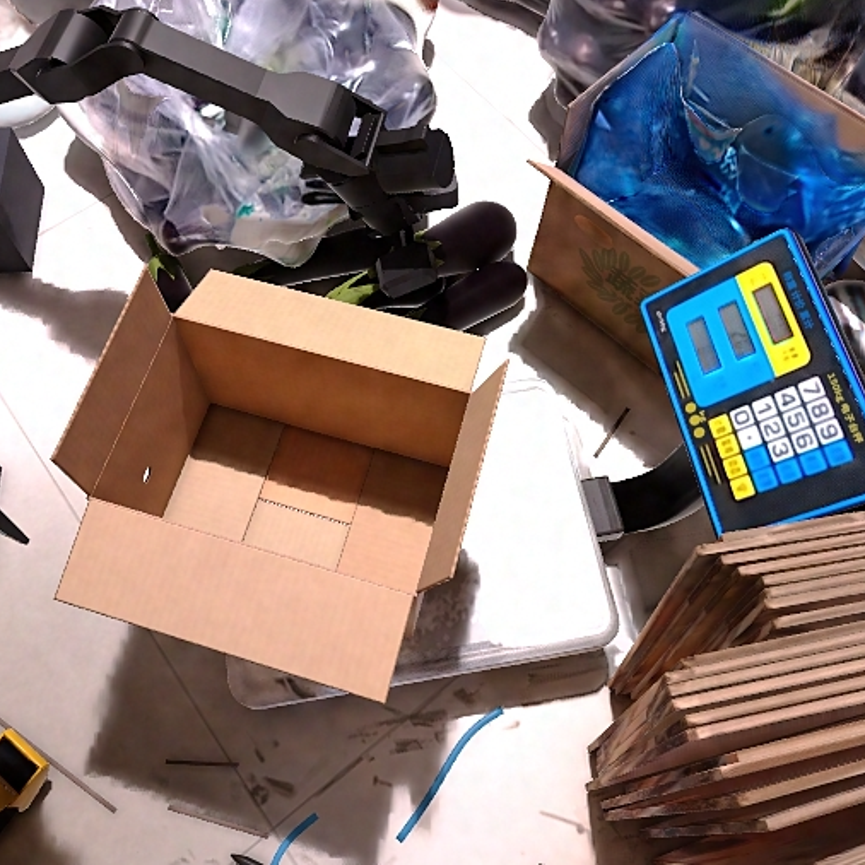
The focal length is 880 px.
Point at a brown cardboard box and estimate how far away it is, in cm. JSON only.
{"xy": [392, 394], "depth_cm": 82.6}
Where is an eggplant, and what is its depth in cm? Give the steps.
Position in the image: (489, 233)
Endpoints: (455, 211), (485, 265)
Size in the image = √((485 − 455)² + (265 − 211)²) = 62 px
Physical size ≈ 7.7 cm
Depth = focal length × physical size ÷ size in the image = 880 × 7.7 ÷ 62 = 109.3 cm
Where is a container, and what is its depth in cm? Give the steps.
Position in the image: (768, 164)
Endpoints: (600, 327), (798, 77)
Size in the image = √((798 − 600)² + (327 − 77)²) = 319 px
Physical size ≈ 35.4 cm
Depth = focal length × physical size ÷ size in the image = 880 × 35.4 ÷ 319 = 97.7 cm
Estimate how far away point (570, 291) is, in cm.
112.9
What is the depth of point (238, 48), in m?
1.052
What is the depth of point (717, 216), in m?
1.011
